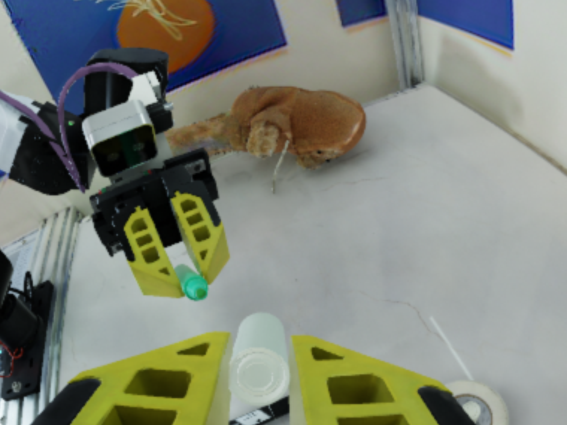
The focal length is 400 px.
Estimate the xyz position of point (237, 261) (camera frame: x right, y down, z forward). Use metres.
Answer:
(-0.056, 0.061, 0.495)

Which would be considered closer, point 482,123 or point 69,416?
point 69,416

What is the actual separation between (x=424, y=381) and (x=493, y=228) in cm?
42.0

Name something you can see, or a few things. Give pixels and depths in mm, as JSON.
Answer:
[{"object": "green pen", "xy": [190, 279], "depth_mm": 233}]

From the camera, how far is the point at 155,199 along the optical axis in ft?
0.947

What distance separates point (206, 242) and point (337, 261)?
227 mm

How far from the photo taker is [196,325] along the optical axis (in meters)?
0.434

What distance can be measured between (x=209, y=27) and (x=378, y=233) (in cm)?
44.1

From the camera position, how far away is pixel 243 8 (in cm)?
62.3

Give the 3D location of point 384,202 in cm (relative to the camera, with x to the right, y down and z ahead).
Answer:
(12.9, -1.4, 50.8)

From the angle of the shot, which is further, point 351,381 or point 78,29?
point 78,29

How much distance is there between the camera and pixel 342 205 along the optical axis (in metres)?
0.525

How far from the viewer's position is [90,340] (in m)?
0.455

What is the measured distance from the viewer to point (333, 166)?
59.6 cm

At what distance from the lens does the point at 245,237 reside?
1.725ft

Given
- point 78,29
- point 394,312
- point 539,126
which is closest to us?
point 394,312

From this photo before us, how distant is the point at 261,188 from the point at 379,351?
0.321 meters

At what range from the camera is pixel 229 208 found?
586 mm
